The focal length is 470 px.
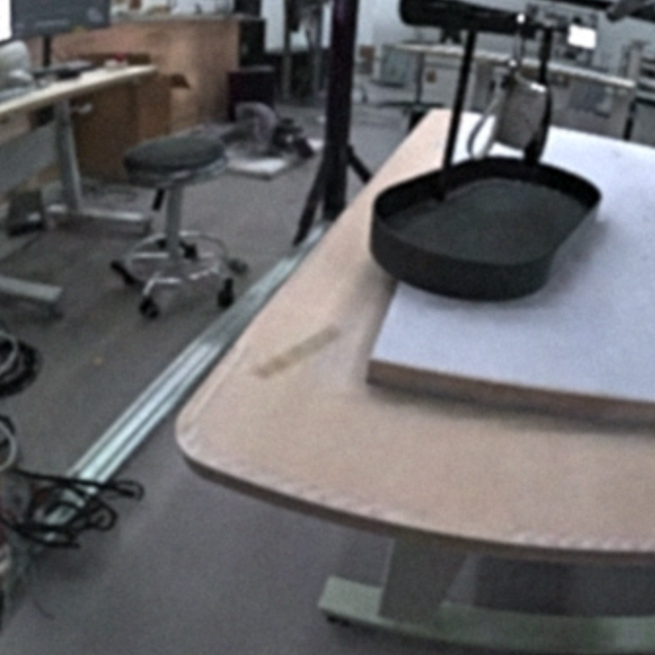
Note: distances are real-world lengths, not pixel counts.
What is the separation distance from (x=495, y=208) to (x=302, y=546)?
0.672 metres

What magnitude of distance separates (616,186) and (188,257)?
4.550 feet

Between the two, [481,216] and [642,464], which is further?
[481,216]

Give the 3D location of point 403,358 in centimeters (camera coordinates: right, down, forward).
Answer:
(4.1, 1.8, 25.4)

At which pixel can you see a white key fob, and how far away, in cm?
(519, 124), 37.5 cm

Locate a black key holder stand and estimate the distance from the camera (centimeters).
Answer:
(427,218), 39.8 centimeters

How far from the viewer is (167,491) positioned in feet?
2.862

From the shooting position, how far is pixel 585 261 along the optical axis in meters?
0.346

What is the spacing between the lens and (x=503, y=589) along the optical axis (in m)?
0.702

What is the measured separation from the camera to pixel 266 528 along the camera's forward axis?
823 millimetres

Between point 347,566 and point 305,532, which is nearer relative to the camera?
point 347,566

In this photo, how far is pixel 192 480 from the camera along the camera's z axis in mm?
901

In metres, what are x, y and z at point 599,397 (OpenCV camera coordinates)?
(0.144, 0.045, 0.223)

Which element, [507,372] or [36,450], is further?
[36,450]

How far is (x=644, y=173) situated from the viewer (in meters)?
0.582

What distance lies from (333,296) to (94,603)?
740mm

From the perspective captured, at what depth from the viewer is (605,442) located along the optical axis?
0.221 metres

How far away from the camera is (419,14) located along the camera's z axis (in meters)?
0.259

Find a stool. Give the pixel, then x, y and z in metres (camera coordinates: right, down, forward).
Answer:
(149,157), at (-0.478, -0.419, 1.106)

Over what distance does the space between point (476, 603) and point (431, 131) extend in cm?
84.4
